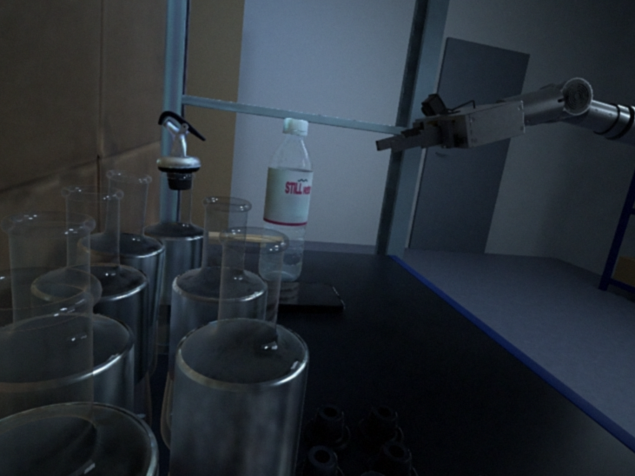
Input: Which of these two is further from the camera: the spot at pixel [142, 36], the glass bottle at pixel [254, 388]?
Output: spot at pixel [142, 36]
Input: How far from the glass bottle at pixel [254, 388] is the single rubber stopper at pixel [387, 428], in m? A rough figure will do. Leave out the unit.
Output: 0.15
Input: Does the single rubber stopper at pixel [387, 428] sit beyond the 0.14 m mark from the camera? Reply YES or NO.
Output: YES
Input: Need depth of the spot at pixel [122, 165] from the camera. [m] A rough figure will do. Leave out the unit.
Output: 0.41
Input: Does the spot at pixel [92, 11] or the spot at pixel [121, 144] sit farther from the camera?
Output: spot at pixel [121, 144]
